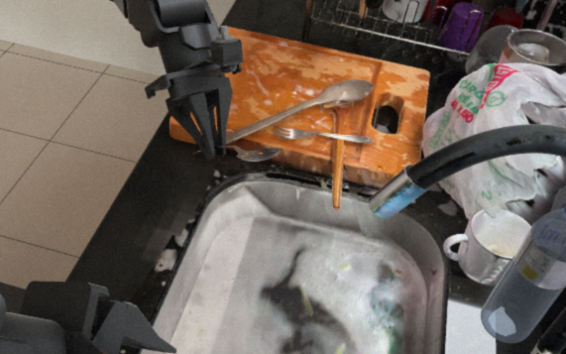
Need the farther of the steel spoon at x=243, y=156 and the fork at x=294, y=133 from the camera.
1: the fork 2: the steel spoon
1
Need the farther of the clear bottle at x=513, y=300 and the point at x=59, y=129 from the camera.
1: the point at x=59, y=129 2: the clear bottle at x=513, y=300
1
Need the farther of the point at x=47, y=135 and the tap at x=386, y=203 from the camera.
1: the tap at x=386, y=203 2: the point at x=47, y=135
2
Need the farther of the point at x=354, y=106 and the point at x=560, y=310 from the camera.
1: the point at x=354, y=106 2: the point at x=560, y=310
1
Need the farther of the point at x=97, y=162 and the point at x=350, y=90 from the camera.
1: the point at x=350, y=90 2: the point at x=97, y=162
2
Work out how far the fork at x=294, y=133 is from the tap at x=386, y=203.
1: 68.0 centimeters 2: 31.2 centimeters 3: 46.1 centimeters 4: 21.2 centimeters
3
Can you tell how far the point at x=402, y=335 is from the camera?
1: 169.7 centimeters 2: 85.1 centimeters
2
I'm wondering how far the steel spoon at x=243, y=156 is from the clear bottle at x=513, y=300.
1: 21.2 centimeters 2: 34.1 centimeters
2
